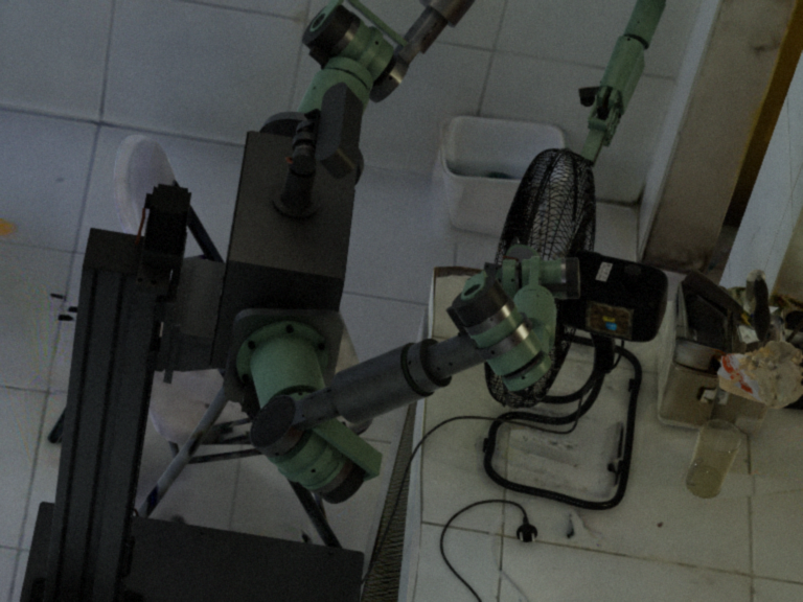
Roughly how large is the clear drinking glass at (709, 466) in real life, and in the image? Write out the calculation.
Physical span: about 13.3 cm
Opposite edges: (700, 497), (725, 421)
Span in the image = sqrt((725 - 700)^2 + (497 - 421)^2) = 80 px
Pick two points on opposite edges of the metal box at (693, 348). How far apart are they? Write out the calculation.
Physical span: about 21.6 cm
Opposite edges: (673, 425), (707, 298)
Span in the image = sqrt((707 - 673)^2 + (425 - 298)^2) = 131 px
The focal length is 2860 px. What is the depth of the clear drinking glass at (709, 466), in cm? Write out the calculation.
Distance = focal length * physical span / span in the image = 2860 * 13.3 / 80 = 475.5 cm
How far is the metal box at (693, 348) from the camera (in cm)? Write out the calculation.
Distance = focal length * physical span / span in the image = 2860 * 21.6 / 131 = 471.6 cm
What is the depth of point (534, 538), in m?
4.421
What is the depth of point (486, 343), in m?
3.571
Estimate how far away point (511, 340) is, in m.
3.559
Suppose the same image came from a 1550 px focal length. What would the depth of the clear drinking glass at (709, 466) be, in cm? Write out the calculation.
Distance = focal length * physical span / span in the image = 1550 * 13.3 / 80 = 257.7 cm
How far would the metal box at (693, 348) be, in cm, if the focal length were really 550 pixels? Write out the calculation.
Distance = focal length * physical span / span in the image = 550 * 21.6 / 131 = 90.7 cm
